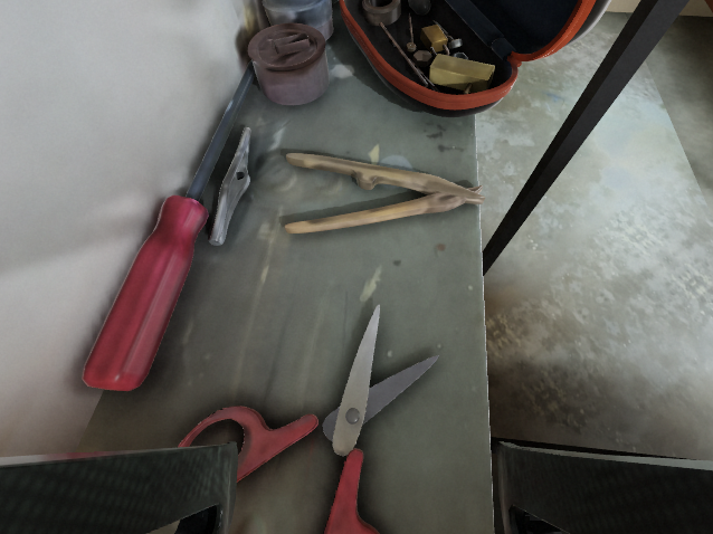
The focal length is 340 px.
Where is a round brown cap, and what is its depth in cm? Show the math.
Position in the image: (298, 77)
Edge pixels: (284, 23), (292, 104)
Apparent size = √((292 - 284)² + (104 - 23)²) = 81 px
Actual size ≈ 6.0 cm
Distance = focal length · actual size / apparent size = 340 · 6.0 / 81 = 25.2 cm
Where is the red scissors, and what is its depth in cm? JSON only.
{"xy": [342, 512], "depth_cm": 13.2}
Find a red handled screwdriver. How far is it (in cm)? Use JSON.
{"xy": [125, 343], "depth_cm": 14.7}
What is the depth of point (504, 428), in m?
1.34
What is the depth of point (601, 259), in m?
1.69
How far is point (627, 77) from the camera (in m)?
0.60
